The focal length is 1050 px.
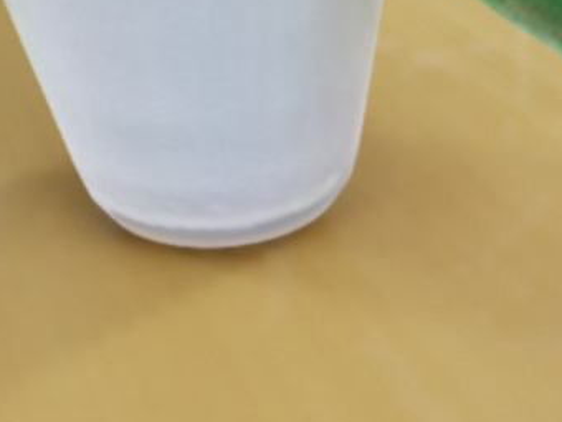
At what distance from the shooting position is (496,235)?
0.272 meters

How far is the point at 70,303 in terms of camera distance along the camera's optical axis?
256 mm

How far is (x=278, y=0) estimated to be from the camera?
226 mm

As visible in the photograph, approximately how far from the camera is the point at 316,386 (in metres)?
0.225

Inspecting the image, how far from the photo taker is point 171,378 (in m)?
0.230

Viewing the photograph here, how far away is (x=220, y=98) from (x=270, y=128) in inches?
0.61

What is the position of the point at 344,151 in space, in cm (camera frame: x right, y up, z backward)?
(1.7, 1.5, -27.2)

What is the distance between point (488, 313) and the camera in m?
0.244

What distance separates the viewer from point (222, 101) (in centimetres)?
23.9

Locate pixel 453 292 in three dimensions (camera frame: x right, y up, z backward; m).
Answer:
(0.042, -0.020, -0.252)

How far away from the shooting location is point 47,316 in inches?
9.93

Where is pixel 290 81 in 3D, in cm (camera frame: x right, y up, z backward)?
(0.2, 2.9, -24.1)

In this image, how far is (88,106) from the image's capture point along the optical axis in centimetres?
24.9

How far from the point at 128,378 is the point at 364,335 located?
0.177 ft
